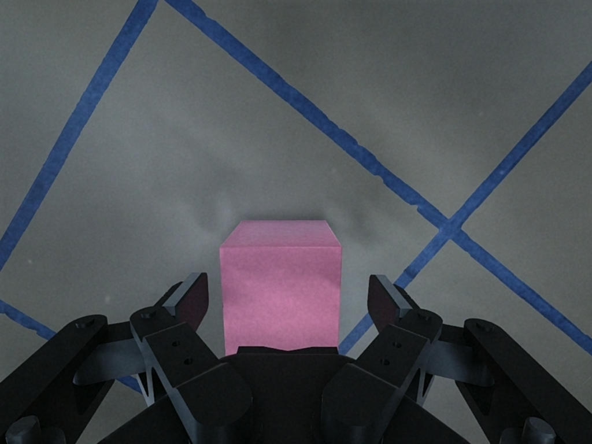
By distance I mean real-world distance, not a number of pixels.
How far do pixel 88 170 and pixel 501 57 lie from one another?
27.2 cm

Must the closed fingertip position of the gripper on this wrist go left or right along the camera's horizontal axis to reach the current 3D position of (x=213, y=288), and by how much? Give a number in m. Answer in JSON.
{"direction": "left", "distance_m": 0.056}

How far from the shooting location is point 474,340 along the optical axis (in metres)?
0.090

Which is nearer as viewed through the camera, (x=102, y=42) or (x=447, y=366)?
(x=447, y=366)

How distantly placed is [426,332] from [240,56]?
0.574ft

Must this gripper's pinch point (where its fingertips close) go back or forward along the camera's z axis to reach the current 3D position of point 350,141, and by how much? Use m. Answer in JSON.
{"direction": "forward", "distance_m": 0.027}

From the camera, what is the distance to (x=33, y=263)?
0.630 ft

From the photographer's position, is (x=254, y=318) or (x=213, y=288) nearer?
(x=254, y=318)

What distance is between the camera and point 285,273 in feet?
0.431

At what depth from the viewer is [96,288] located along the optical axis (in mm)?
197

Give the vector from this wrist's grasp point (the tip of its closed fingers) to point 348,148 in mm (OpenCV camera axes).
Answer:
(39, -83, 28)

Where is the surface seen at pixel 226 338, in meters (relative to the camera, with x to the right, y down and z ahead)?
(-0.035, 0.059, 0.138)

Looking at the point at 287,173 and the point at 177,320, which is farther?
the point at 287,173

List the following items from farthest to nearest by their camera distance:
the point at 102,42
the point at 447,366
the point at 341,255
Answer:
the point at 102,42 > the point at 341,255 > the point at 447,366

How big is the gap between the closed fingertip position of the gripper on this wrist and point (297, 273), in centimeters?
2.4

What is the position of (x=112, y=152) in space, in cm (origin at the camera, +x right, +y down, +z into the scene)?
(-11.8, -4.5, 17.7)

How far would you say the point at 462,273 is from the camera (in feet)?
0.660

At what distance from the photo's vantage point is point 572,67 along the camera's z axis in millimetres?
173

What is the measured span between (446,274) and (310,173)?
124 mm

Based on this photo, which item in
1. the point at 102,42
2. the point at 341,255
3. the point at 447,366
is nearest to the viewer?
the point at 447,366

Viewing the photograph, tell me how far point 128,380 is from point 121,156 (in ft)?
0.557

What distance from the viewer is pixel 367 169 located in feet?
0.602

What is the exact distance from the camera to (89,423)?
221 millimetres

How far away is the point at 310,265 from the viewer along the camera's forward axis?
0.131m

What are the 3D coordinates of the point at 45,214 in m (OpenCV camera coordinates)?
(-0.168, -0.005, 0.185)

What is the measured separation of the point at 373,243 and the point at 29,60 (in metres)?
0.244

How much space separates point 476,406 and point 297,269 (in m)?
0.080
